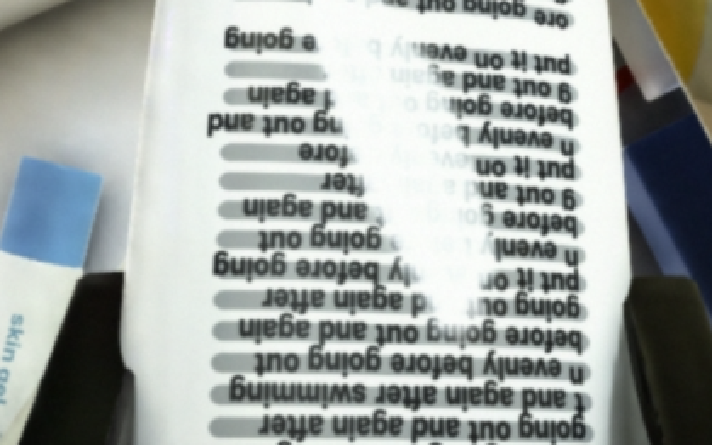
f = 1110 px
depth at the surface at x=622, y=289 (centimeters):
8.8
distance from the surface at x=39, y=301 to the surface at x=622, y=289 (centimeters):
15.6
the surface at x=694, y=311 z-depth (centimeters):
8.7
